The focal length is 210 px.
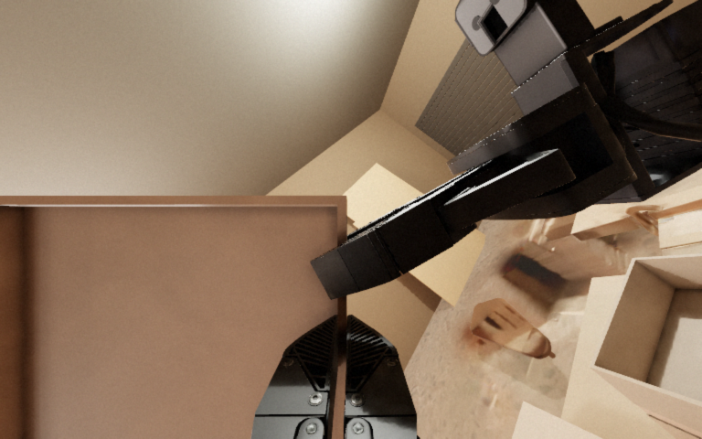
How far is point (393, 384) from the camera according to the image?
3.19 inches

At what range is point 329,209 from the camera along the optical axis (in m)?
0.145

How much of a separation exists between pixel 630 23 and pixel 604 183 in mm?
106

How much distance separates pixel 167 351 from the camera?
0.474ft

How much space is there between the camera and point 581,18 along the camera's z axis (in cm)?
11.9

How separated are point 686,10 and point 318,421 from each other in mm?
280

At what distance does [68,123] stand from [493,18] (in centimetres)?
202.5

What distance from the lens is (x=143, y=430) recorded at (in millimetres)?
144

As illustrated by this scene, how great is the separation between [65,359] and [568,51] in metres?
0.380

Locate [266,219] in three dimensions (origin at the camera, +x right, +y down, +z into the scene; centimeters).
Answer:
(-6.0, 0.0, 14.5)

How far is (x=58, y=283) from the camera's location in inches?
5.69

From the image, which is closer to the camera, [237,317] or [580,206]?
[580,206]

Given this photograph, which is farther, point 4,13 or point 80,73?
point 80,73

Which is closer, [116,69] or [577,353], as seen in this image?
[577,353]

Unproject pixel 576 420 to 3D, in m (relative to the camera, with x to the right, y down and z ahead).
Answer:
(0.571, 0.509, 0.521)

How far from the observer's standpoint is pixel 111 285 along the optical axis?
14.5cm

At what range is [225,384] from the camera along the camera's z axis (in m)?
0.145
